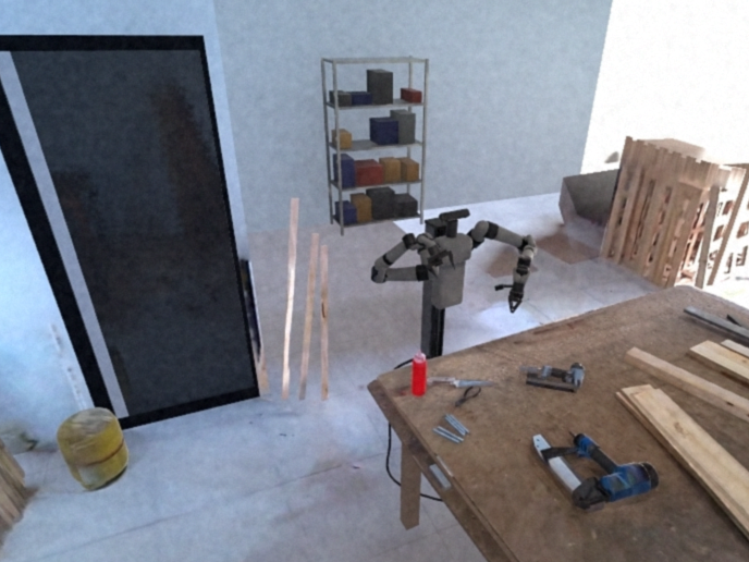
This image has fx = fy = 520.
which is deeper the blue nail gun @ <639, 481> or the long grey bar @ <724, 326>
=> the long grey bar
Who's farther from the camera here, the yellow cylinder or the long pale wooden board @ <684, 434>?
=> the yellow cylinder
What's the overall length of the yellow cylinder in metres?
=> 0.43 m
